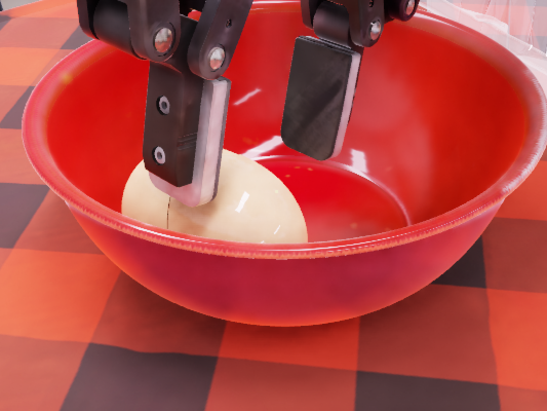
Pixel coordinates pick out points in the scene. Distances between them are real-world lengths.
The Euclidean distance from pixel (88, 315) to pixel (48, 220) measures 5.6 cm.
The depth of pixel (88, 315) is 25.1 cm.
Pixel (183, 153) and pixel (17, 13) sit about 28.6 cm from each other.
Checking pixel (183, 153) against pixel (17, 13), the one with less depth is pixel (183, 153).
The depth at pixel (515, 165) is 21.7 cm.
